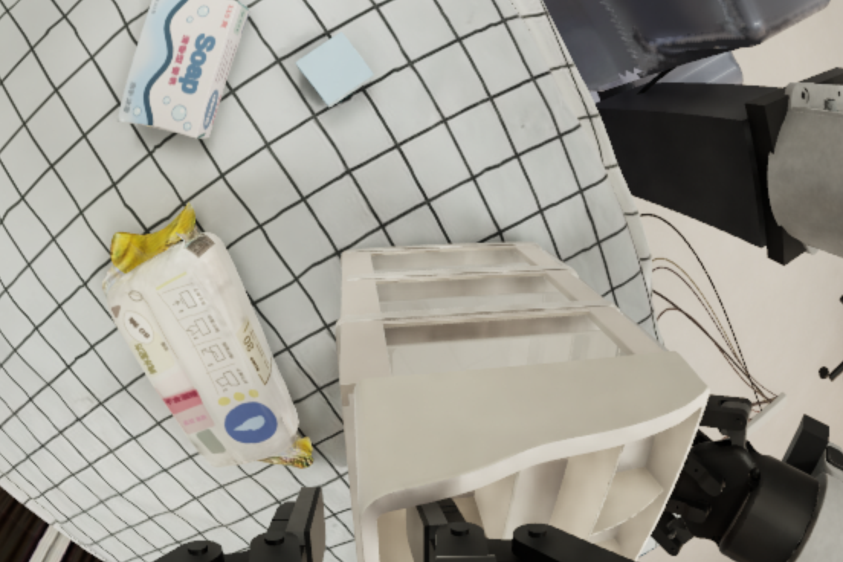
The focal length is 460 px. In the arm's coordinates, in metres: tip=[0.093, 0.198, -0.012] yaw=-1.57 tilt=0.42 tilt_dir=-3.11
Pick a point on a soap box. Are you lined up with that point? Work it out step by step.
Soap box: at (179, 38)
Going straight down, the gripper lands at: (358, 430)
Error right in the image ≈ -0.101 m
Error up in the image ≈ 0.186 m
Image right, in the arm's axes = (cos(yaw), sin(yaw)) = (cos(-1.57), sin(-1.57)) = (0.001, -1.000)
Image up, in the arm's axes = (-sin(yaw), cos(yaw)) = (1.000, 0.001)
Move = error right × image right + error up × image up = -0.101 × (0.001, -1.000) + 0.186 × (1.000, 0.001) = (0.186, 0.101) m
New position = tip + move = (0.093, 0.198) + (0.186, 0.101) = (0.279, 0.299) m
Length of the move = √(0.186² + 0.101²) = 0.212 m
Lined up (within 0.02 m)? 0.212 ≥ 0.02, so no
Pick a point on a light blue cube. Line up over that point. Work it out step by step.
Light blue cube: at (326, 71)
Going straight down, the gripper lands at: (358, 430)
Error right in the image ≈ -0.009 m
Error up in the image ≈ 0.152 m
Image right, in the arm's axes = (cos(yaw), sin(yaw)) = (cos(-1.57), sin(-1.57)) = (0.001, -1.000)
Image up, in the arm's axes = (-sin(yaw), cos(yaw)) = (1.000, 0.001)
Move = error right × image right + error up × image up = -0.009 × (0.001, -1.000) + 0.152 × (1.000, 0.001) = (0.152, 0.009) m
New position = tip + move = (0.093, 0.198) + (0.152, 0.009) = (0.245, 0.207) m
Length of the move = √(0.152² + 0.009²) = 0.152 m
Already lined up (within 0.02 m)? 0.152 ≥ 0.02, so no
